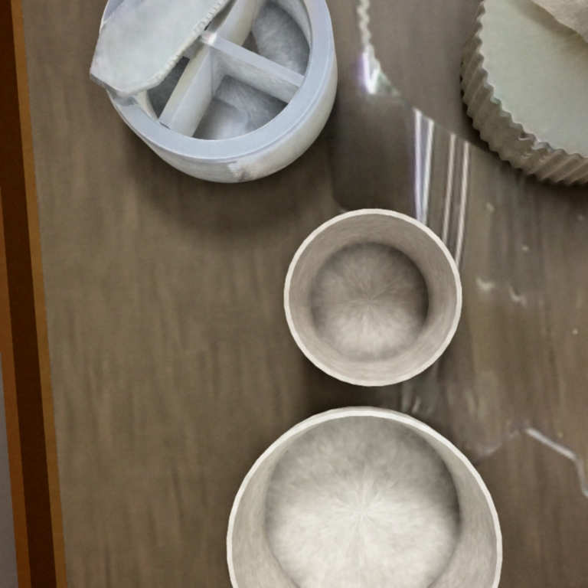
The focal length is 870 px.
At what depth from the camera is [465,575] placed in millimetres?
300

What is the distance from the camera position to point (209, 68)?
0.309 m

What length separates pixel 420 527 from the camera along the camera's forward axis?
322mm

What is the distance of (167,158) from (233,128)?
0.106 ft

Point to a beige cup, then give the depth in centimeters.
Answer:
(397, 308), 32.5 centimeters

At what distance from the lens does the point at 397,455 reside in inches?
12.73

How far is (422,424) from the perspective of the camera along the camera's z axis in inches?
10.87

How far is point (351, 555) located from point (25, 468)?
77.0 centimetres

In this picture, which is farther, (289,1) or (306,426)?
(289,1)

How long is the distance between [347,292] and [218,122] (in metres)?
0.081

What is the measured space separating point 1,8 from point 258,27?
2.782 ft

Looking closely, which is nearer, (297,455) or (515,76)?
(515,76)

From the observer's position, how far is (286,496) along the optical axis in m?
0.326

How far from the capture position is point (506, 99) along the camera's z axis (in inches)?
11.20

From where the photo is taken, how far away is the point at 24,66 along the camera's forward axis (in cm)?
109.7

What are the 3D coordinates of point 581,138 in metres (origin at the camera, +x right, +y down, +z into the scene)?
(0.093, -0.050, 0.282)

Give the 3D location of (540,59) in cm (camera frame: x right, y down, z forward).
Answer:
(7.9, -7.5, 28.0)

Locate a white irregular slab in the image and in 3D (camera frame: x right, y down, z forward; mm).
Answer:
(159, 30), at (-45, -88, 290)
